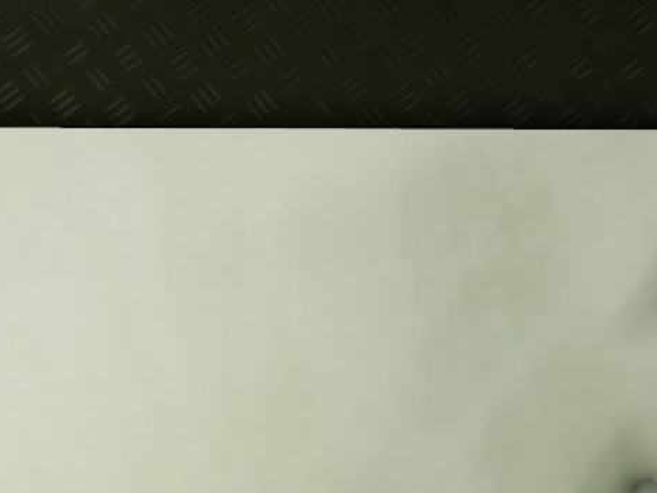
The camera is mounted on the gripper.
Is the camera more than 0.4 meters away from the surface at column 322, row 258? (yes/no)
No.
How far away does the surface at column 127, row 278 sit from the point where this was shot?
Close to 0.185 meters.
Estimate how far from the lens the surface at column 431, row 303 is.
Around 0.190 meters.
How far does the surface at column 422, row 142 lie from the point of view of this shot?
It's 0.192 meters away.
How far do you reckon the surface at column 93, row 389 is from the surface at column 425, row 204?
Best guess: 0.078 meters.
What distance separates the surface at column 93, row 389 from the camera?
Roughly 0.183 meters.
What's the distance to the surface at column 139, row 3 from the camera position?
0.195 meters.
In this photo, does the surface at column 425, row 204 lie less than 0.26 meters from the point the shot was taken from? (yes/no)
Yes.
